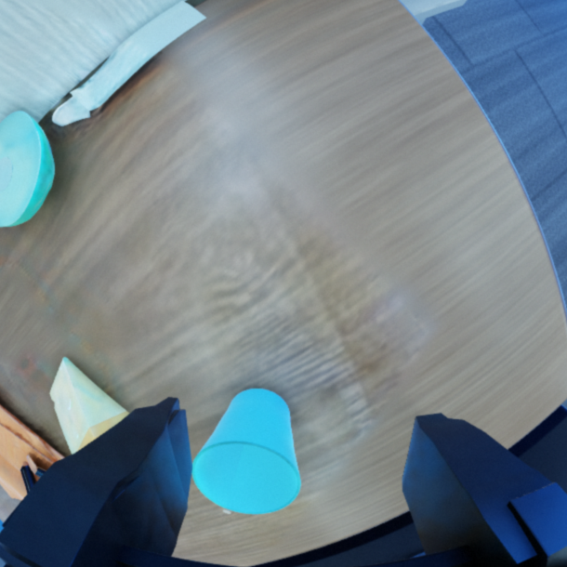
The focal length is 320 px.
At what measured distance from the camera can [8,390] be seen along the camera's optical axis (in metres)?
0.17

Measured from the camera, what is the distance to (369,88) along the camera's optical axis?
128 millimetres

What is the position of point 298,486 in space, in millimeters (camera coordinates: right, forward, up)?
(5, 107, -79)

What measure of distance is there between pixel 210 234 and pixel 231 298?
0.104 feet

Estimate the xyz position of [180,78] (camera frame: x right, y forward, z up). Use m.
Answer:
(-0.053, 0.131, 0.102)

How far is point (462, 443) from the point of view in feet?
0.16

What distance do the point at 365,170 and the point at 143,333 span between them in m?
0.14

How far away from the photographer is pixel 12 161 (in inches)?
4.42

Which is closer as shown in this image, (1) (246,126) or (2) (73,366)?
(1) (246,126)

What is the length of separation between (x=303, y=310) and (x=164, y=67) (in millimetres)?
144

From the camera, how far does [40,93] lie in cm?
11.5

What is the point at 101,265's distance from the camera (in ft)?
0.49

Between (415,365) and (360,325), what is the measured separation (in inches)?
1.54

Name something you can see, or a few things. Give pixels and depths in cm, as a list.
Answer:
- blue cup (257, 484): 12.7 cm
- turquoise rounded toy (30, 176): 11.3 cm

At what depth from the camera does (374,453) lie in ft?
0.54

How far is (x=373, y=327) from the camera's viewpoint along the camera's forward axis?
5.88 inches
